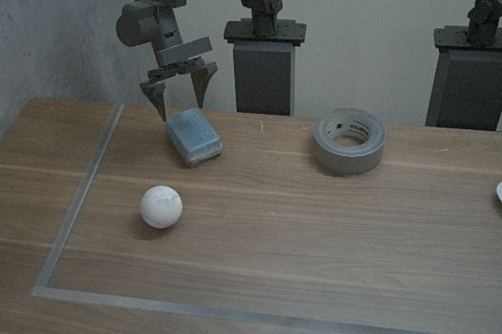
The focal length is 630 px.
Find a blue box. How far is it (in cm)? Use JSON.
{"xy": [214, 153], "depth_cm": 123.2}
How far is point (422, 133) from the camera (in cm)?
125.3
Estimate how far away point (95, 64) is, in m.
1.786
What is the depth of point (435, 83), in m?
1.610
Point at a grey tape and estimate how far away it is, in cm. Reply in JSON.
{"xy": [360, 120], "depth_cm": 122.6}
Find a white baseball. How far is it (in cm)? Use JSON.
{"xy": [167, 202], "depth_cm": 108.2}
